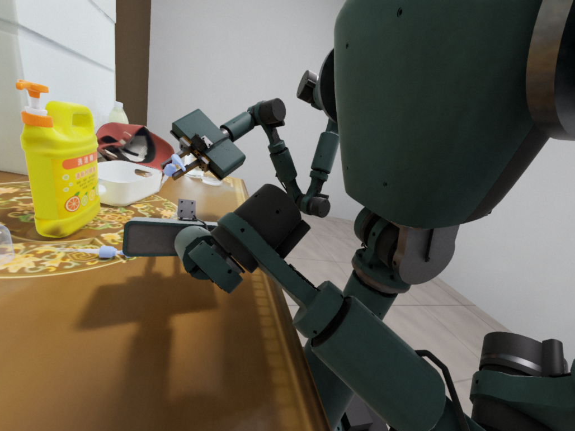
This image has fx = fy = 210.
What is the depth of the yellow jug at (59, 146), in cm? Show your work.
Physical size ≈ 22.7 cm
Edge pixels: (51, 100), (75, 231)
Size in pixels = sqrt((75 - 51)^2 + (231 - 100)^2) = 133 px
Depth = focal length * physical size / size in pixels = 210 * 22.7 / 133 = 35.8 cm
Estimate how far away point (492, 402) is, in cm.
18.9
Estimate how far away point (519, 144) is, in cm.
21.4
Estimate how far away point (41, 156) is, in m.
0.335
